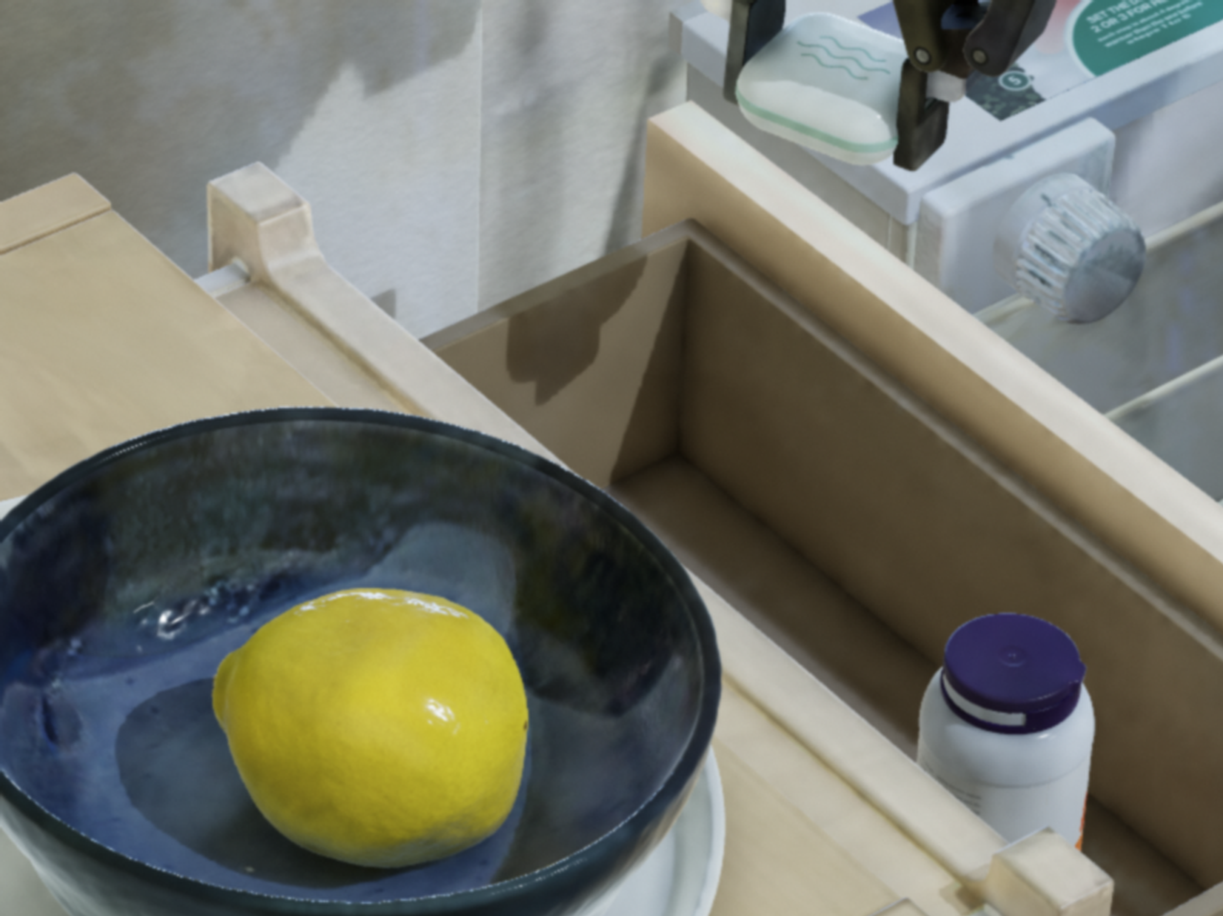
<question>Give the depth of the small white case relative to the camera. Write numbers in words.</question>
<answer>One hundred sixty centimetres.</answer>
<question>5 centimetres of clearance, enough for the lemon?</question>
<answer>No.</answer>
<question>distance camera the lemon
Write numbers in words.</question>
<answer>One hundred thirty-two centimetres.</answer>
